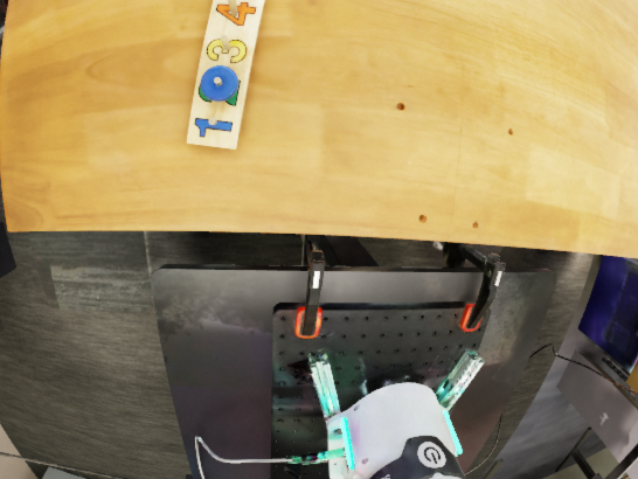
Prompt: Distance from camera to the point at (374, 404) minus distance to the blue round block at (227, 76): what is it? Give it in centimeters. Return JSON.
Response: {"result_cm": 8.3}

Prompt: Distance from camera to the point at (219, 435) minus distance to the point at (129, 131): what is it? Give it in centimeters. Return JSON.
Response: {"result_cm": 13.3}

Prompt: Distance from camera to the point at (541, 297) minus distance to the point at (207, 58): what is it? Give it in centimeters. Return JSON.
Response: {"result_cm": 15.3}

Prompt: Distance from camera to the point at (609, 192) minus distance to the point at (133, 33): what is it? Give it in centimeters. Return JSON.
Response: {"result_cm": 13.8}

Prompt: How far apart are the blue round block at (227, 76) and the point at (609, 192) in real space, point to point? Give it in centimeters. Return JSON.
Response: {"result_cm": 61.1}

